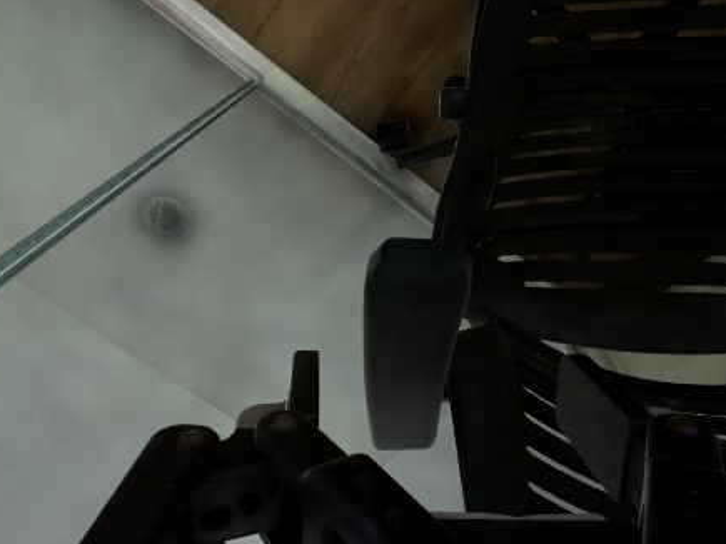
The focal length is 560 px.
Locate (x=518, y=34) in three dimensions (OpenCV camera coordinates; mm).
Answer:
(129, -201, 482)

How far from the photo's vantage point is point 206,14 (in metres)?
0.937

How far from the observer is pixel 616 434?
0.135 metres

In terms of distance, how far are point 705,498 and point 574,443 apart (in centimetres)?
6.6

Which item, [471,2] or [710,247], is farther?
[471,2]

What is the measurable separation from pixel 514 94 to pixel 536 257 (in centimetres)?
65.2

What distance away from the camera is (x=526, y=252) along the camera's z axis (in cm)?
59.8

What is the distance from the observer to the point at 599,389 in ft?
0.469

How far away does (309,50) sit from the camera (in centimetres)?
96.1

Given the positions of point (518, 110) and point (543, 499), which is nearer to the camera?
point (543, 499)

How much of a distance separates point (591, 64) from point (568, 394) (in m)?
0.458

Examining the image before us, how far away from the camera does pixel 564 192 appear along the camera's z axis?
0.576m

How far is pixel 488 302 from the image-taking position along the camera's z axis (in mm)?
604

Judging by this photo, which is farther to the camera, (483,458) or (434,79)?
(434,79)

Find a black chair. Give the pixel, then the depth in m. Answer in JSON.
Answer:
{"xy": [693, 120], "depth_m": 0.563}

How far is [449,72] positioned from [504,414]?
0.724 metres

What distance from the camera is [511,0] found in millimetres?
466

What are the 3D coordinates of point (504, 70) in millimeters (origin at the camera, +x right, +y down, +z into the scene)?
(121, -174, 493)
